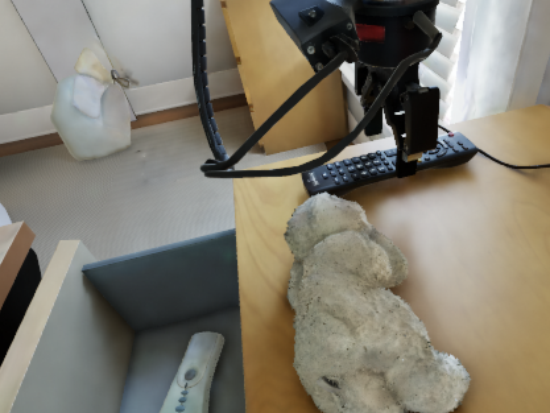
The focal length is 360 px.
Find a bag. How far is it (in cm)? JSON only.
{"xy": [85, 91], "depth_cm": 184.0}
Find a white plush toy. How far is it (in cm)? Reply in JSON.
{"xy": [333, 239], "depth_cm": 28.4}
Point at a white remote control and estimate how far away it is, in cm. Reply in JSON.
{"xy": [191, 385], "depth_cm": 46.8}
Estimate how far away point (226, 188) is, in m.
1.715
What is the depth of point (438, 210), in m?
0.388
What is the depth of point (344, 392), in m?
0.226
